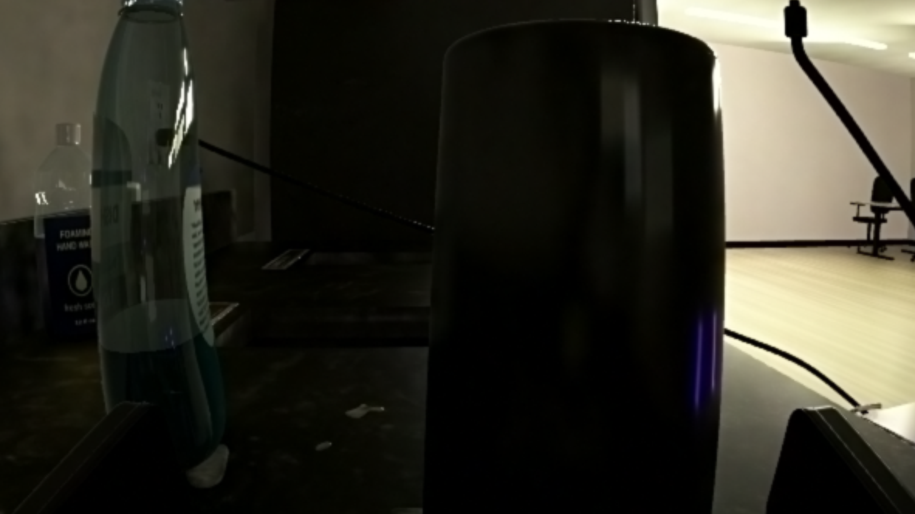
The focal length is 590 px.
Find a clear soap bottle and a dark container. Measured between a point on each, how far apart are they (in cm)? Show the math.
Clear soap bottle: pixel (149, 250), depth ≈ 20.9 cm
Dark container: pixel (544, 126), depth ≈ 11.4 cm
Gap in the image plane ≈ 15.2 cm
Depth gap = 20.9 − 11.4 = 9.5 cm
Total distance = √(gap in the image plane² + depth gap²) = √(15.2² + 9.5²) = 17.9 cm
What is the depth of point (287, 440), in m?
0.272
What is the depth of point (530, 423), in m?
0.118
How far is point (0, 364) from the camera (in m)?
0.322
